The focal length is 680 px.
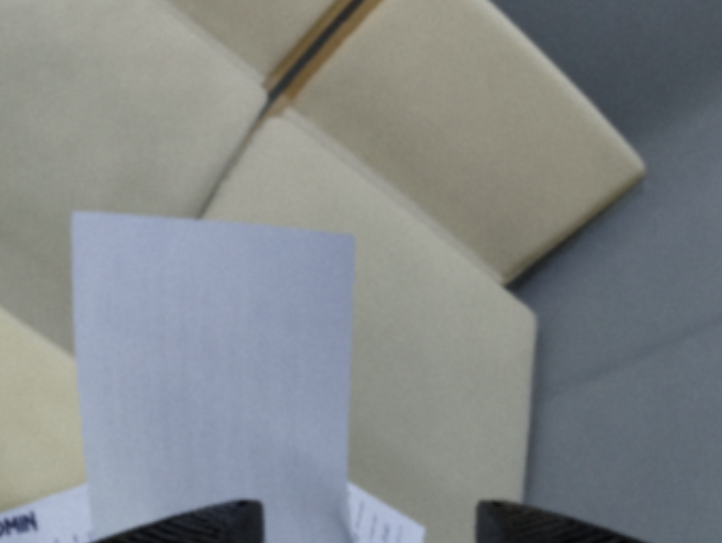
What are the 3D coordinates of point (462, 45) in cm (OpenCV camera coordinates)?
(20.3, -45.7, 131.0)

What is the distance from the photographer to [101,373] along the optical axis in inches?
12.03

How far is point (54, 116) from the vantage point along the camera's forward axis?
0.93 meters

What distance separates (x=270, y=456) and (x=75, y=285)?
0.553 feet

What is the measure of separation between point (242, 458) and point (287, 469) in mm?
27

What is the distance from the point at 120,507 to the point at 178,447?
87 mm

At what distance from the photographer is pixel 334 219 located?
3.965 feet

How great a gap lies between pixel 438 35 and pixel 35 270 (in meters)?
0.89

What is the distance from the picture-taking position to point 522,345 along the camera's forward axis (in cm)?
140.3

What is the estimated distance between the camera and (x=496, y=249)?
1588 mm

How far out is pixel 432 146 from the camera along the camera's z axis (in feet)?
4.76

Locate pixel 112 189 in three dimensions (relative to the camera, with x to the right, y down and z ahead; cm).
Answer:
(-36.6, -12.4, 94.7)

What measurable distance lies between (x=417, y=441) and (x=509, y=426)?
0.26 meters

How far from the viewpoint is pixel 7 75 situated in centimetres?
90.8

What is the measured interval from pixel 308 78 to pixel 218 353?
4.158 feet

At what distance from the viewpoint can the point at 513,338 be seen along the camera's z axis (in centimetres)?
139.3

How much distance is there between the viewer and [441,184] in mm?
1504

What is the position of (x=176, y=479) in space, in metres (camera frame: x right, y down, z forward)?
(-0.075, 0.084, 0.258)
